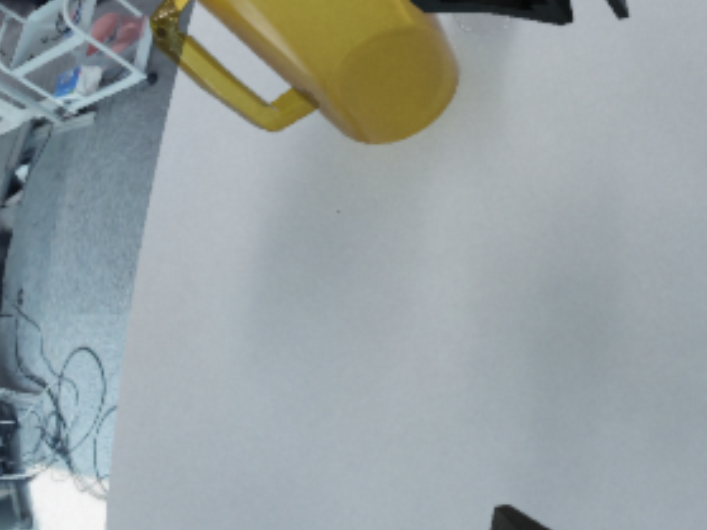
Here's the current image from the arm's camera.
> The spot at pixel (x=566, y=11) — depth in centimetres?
I'd say 26.6 cm.
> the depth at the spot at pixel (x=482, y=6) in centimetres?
28.6 cm.
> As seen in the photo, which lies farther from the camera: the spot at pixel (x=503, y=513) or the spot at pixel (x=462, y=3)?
The spot at pixel (x=462, y=3) is more distant.
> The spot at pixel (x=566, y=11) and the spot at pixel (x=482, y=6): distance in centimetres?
Approximately 4.3 cm.
